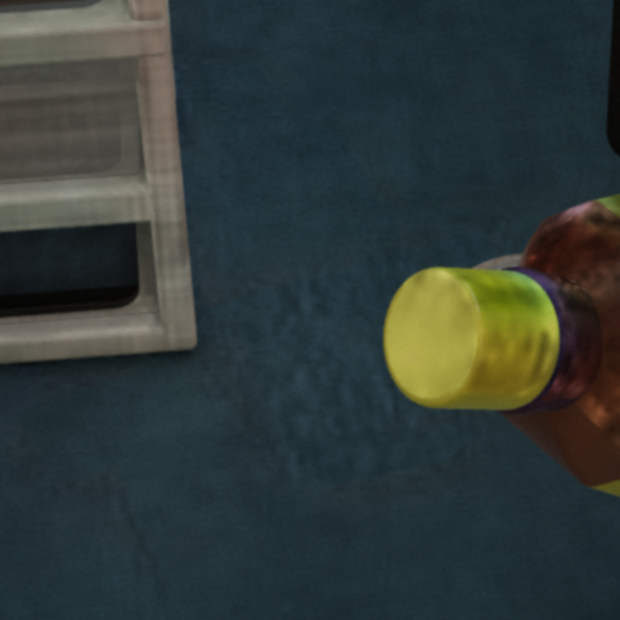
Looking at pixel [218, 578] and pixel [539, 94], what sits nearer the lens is pixel [218, 578].
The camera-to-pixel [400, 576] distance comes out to 78 centimetres.
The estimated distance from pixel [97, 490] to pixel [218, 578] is 6 centimetres.
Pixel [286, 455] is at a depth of 82 centimetres.
